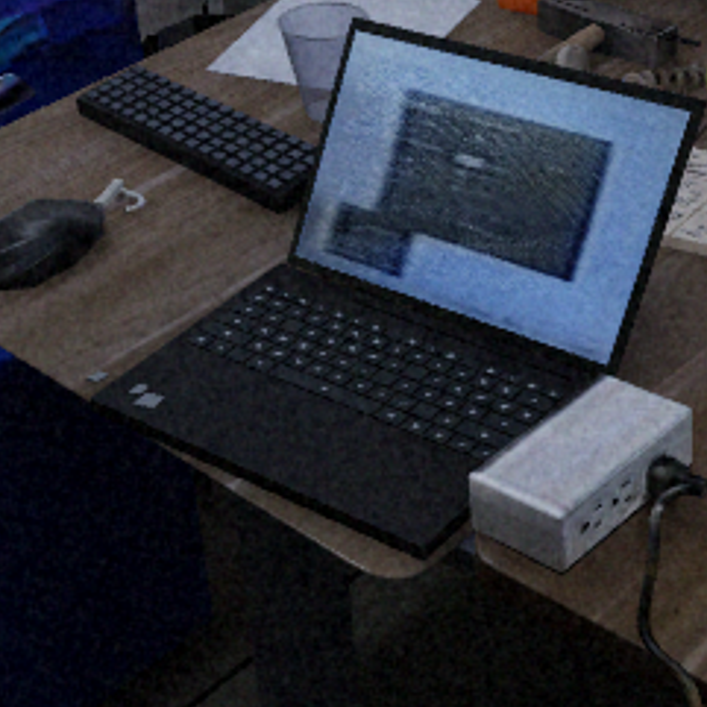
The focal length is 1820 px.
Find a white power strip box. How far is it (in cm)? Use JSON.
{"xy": [552, 526], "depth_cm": 107.8}
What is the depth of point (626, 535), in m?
1.123
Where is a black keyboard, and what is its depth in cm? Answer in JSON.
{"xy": [215, 127], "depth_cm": 169.1}
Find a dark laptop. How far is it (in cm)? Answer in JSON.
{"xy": [300, 385], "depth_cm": 134.4}
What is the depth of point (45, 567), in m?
2.115
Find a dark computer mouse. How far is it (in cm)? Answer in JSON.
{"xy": [39, 224], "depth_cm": 153.6}
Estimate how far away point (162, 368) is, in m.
1.381
